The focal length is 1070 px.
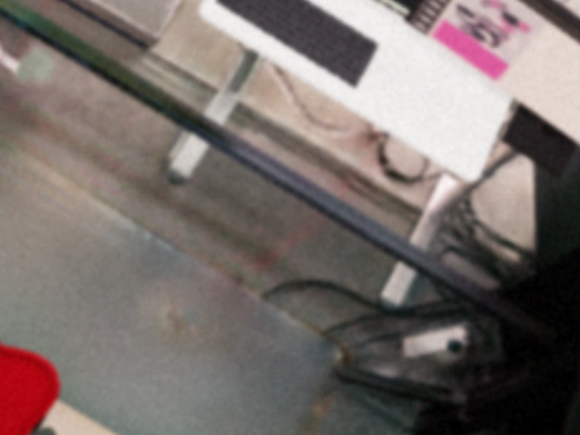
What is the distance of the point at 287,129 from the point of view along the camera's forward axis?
3.382 metres

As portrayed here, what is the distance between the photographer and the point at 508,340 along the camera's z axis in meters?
3.316

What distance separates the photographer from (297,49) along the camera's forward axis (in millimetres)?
2623

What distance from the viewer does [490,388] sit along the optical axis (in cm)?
276.5

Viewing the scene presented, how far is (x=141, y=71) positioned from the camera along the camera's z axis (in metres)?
3.300
